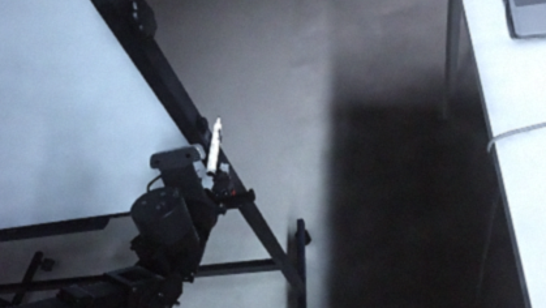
Q: Need the farther of the marker pen at <210, 169> and the surface at <359, 240> from the camera. Tell me briefly.
A: Looks like the surface at <359, 240>.
Q: Is the surface at <86, 155> at less than 29 cm from the camera?
A: Nope
Q: What's the distance from my viewpoint to the surface at <282, 187>? Tell me briefly.
A: Approximately 162 cm.
Q: When you look at this photo, can you tell me which of the two, the surface at <349, 128> or the surface at <404, 25>, is positioned farther away from the camera that took it? Answer in a sentence.
A: It would be the surface at <404, 25>.
